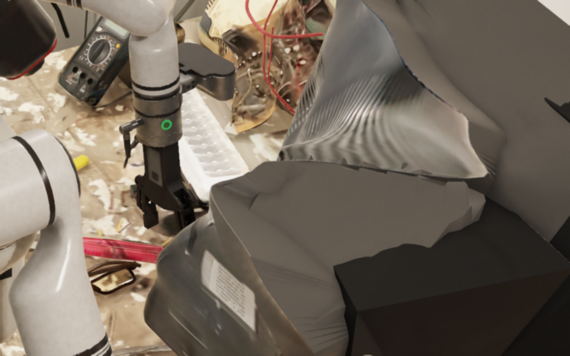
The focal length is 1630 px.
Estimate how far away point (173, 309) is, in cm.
172.3
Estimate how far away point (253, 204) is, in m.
1.607
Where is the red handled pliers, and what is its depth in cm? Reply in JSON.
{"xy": [104, 245], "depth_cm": 206.9}
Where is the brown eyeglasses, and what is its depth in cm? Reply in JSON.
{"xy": [112, 276], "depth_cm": 206.3}
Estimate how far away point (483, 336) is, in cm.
166.1
